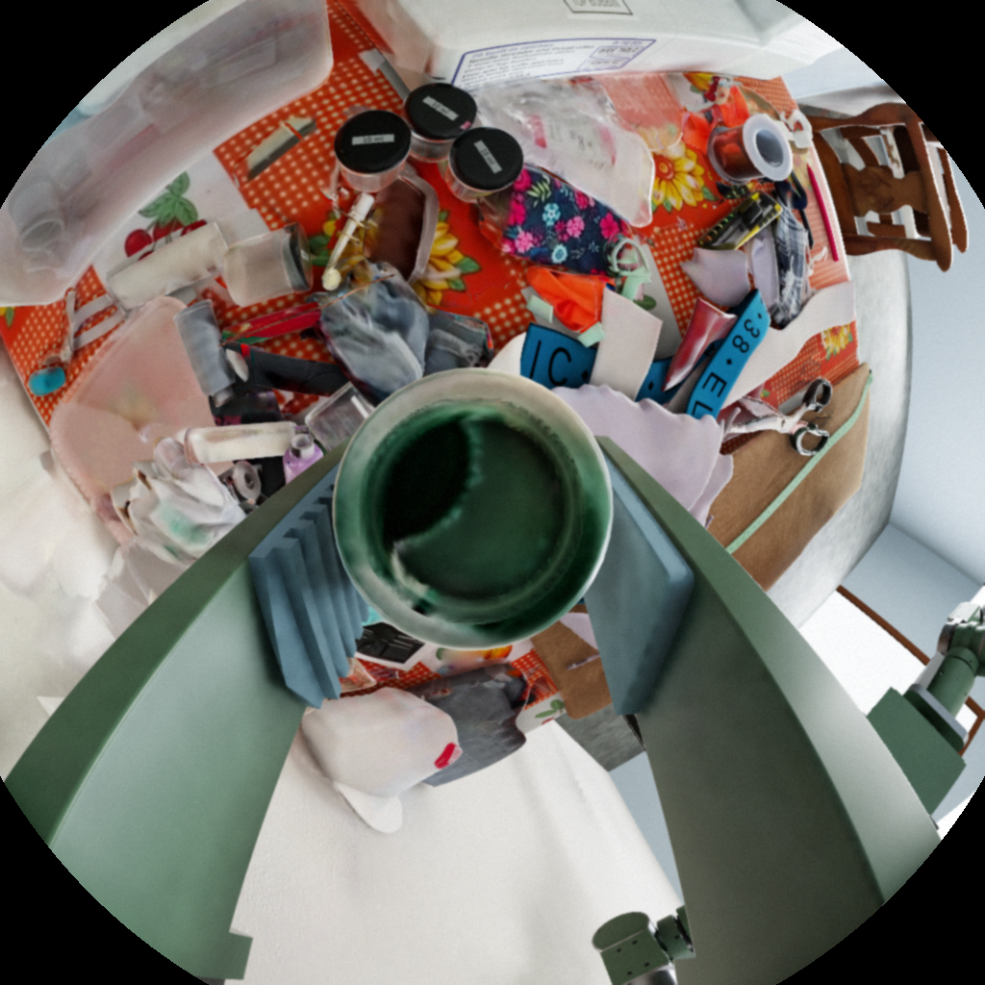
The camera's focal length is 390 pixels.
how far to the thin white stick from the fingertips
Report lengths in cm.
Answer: That's about 20.9 cm.
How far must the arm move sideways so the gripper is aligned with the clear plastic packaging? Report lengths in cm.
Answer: My estimate is 3.4 cm right.
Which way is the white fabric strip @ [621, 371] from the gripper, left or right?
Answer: Right for the white fabric strip @ [621, 371].
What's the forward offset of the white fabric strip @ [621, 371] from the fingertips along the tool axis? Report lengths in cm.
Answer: I'd say 20.4 cm.
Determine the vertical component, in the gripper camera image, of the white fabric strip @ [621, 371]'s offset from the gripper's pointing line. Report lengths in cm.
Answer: Looks like 0.5 cm up.
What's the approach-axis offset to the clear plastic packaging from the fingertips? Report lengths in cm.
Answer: 17.5 cm forward.
